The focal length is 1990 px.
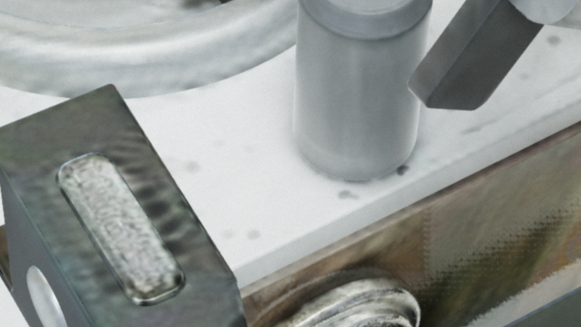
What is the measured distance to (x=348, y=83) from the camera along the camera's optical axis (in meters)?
0.41

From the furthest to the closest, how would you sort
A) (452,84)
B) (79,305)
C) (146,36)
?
(146,36) → (452,84) → (79,305)

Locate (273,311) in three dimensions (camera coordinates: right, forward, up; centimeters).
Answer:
(-0.4, 44.3, -3.3)

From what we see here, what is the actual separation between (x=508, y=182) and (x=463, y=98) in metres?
0.07

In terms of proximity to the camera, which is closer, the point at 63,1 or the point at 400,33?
the point at 400,33

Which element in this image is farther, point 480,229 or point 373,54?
point 480,229

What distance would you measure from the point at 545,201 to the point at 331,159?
71mm

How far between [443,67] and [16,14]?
11.9 centimetres

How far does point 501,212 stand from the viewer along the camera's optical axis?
0.47 metres

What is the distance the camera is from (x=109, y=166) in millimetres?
209

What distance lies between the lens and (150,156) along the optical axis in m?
0.21

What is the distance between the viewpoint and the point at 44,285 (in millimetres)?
209

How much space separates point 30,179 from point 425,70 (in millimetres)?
184

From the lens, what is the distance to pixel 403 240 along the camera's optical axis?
452 millimetres

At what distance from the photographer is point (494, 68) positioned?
0.39 metres

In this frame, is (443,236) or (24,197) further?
(443,236)

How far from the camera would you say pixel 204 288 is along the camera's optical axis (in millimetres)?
200

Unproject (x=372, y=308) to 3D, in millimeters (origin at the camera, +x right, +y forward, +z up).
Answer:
(19, 457, -33)

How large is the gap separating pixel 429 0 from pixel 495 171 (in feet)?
0.21

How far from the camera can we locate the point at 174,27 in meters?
0.45

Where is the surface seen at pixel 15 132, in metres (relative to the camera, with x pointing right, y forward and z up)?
(-0.029, 0.212, 0.003)

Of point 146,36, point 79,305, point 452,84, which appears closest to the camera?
point 79,305
